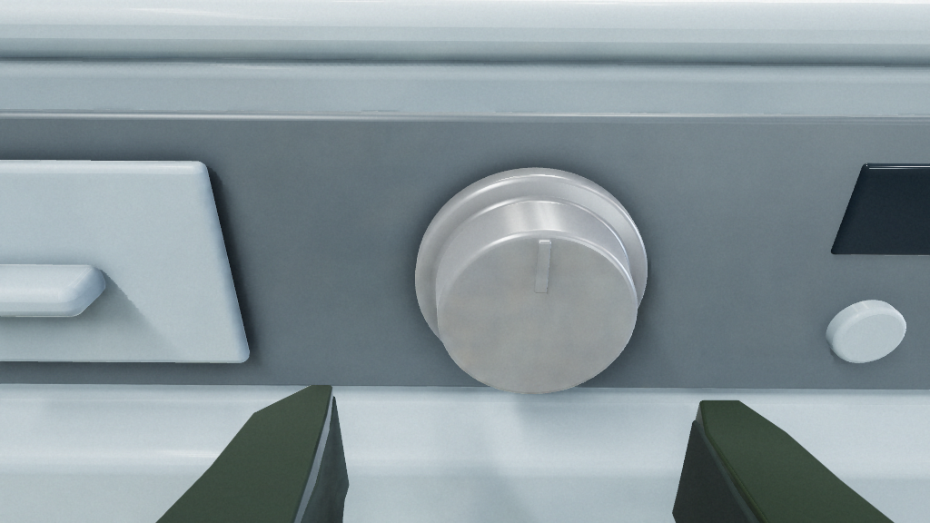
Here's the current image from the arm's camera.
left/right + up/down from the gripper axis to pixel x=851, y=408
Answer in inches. right 3.7, down 1.4
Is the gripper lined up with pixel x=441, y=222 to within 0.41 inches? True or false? false
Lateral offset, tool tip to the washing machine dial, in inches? right 0.5
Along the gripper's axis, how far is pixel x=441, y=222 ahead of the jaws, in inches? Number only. 1.4
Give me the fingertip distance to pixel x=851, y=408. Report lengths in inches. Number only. 4.3
